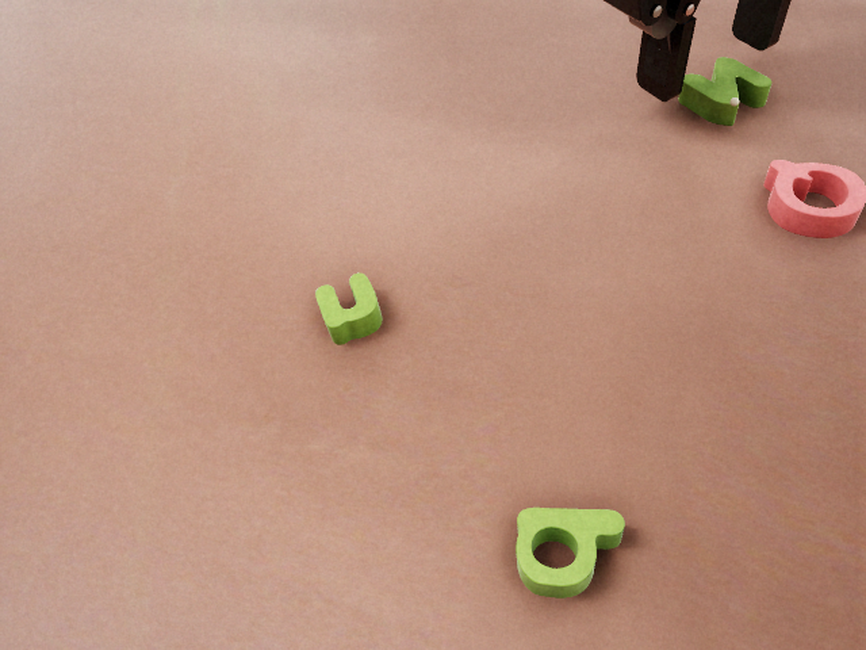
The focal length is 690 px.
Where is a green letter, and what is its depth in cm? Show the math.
Location: (562, 524)
Opposite edges: (568, 596), (571, 509)
Apparent span = sqrt((571 - 568)^2 + (596 - 509)^2) = 87 px
True span ≈ 2.4 cm
Depth = focal length * true span / apparent span = 690 * 2.4 / 87 = 19.0 cm
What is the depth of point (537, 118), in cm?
34.0
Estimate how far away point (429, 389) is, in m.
0.251
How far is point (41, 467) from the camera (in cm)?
25.2
